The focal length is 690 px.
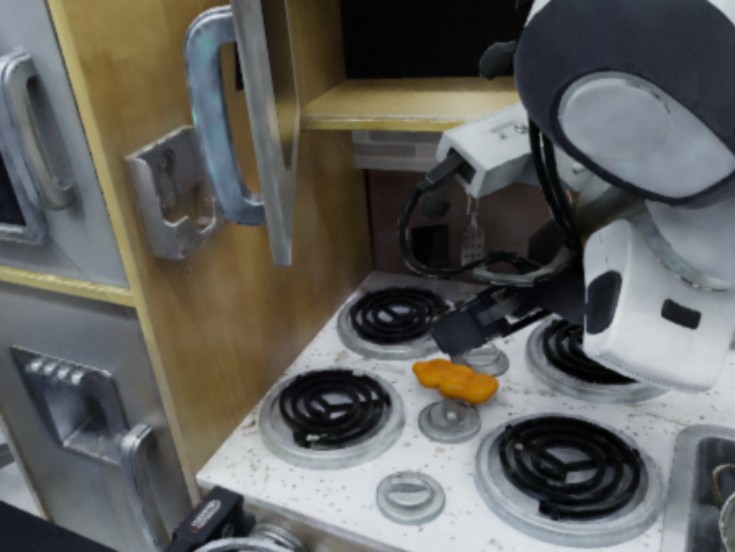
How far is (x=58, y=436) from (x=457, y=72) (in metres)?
0.537

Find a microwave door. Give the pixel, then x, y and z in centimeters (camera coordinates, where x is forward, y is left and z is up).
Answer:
(246, 25), at (31.0, 5.5, 11.3)

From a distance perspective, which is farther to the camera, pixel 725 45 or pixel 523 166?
pixel 523 166

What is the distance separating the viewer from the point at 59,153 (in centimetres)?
45.5

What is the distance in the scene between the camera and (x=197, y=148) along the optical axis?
50.7 centimetres

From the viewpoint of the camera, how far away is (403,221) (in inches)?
14.60

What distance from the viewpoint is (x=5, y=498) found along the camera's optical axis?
1324mm

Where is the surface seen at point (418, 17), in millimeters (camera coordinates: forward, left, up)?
(684, -46, 247)

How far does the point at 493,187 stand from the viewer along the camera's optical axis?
0.393 m

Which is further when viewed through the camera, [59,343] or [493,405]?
[493,405]

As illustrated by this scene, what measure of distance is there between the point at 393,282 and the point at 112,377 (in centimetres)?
38.5

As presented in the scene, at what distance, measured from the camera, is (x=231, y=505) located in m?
0.309

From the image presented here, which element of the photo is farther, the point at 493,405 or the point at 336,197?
the point at 336,197

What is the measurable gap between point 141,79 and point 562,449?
0.432 metres

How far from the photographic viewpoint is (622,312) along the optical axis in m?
0.349

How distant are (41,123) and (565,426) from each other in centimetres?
46.4

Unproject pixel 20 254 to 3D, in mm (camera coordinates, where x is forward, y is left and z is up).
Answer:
(534, 285, 18)

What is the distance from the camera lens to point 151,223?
0.472m
